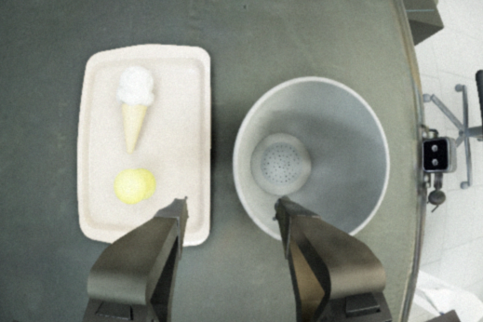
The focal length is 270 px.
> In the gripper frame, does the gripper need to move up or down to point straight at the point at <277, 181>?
down
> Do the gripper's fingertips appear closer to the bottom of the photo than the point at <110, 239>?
no
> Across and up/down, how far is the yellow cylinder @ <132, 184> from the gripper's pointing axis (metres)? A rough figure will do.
left 0.09; down 0.04
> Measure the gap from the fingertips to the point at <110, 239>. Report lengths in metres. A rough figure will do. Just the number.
0.19
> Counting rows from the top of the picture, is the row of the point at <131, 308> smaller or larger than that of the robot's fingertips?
larger
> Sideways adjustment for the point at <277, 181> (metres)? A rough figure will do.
right 0.05
